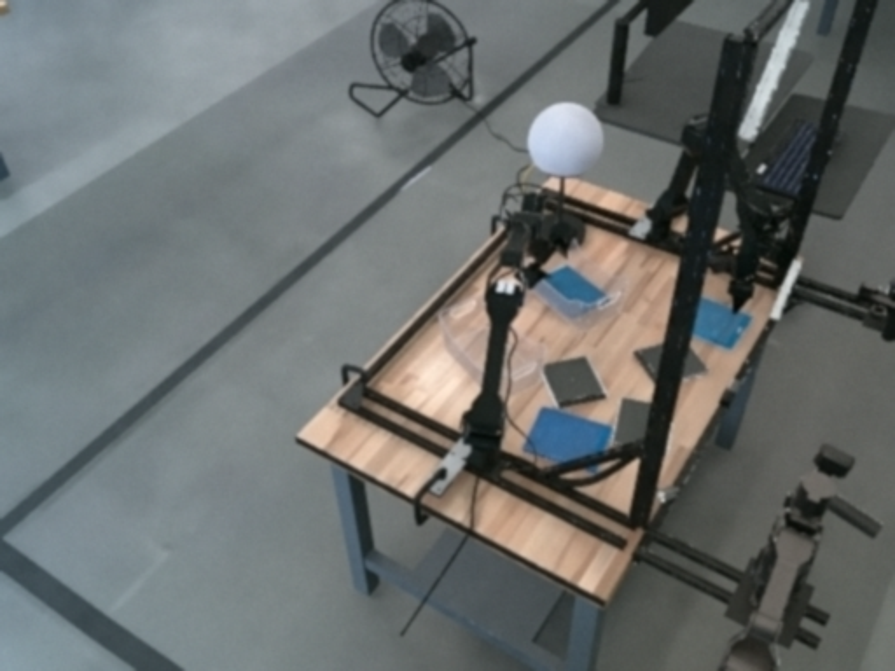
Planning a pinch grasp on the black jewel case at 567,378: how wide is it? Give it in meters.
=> 0.13
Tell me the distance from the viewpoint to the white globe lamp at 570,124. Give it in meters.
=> 2.24
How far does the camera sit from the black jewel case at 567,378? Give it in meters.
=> 2.14
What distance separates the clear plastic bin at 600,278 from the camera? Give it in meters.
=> 2.34
